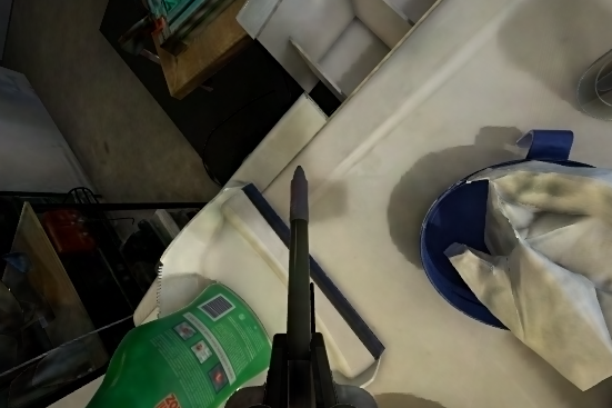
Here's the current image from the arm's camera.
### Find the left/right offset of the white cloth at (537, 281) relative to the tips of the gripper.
About 123 mm to the right.

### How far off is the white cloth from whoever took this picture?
Looks like 121 mm.

